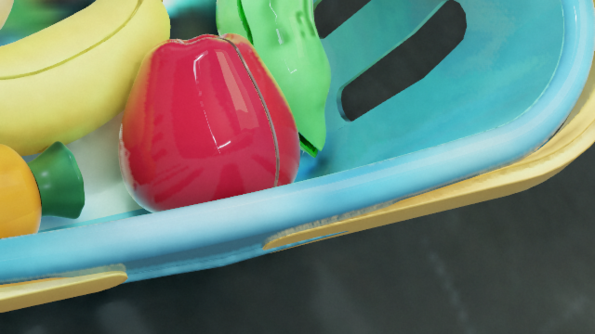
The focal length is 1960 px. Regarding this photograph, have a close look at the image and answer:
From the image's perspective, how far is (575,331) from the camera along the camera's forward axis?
0.635 meters

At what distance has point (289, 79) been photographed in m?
0.594

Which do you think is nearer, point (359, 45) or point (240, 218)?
point (240, 218)

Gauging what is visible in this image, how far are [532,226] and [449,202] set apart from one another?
15.0cm

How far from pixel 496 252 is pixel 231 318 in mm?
95

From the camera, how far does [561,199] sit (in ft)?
2.139

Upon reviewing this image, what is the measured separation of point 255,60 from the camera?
22.54 inches

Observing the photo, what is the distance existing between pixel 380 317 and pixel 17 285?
18.8 cm

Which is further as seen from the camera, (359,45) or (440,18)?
(440,18)

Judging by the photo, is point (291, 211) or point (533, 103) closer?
point (291, 211)

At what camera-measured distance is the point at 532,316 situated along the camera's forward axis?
2.074ft

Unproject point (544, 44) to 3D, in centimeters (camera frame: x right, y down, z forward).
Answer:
(6.7, -3.3, 53.0)

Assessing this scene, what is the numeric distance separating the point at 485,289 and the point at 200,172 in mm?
121

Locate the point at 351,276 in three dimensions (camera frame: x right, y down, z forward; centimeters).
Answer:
(1.7, 3.4, 61.7)

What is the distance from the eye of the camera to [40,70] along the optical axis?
570 millimetres

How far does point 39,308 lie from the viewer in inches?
22.83

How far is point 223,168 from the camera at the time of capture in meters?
0.557

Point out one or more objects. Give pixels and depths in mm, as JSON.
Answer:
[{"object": "red rounded toy", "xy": [286, 139], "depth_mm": 569}]
